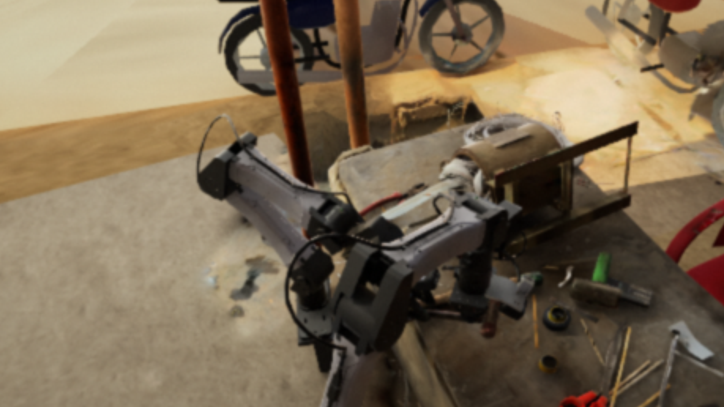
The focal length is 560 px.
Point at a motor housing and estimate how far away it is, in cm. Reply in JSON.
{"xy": [540, 160], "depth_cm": 118.3}
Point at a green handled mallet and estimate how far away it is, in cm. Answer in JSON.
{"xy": [585, 289], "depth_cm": 119.3}
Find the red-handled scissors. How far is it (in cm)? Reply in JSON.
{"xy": [606, 384], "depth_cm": 107.5}
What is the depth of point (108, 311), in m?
1.629
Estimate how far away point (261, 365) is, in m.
1.466
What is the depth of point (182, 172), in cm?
206.1
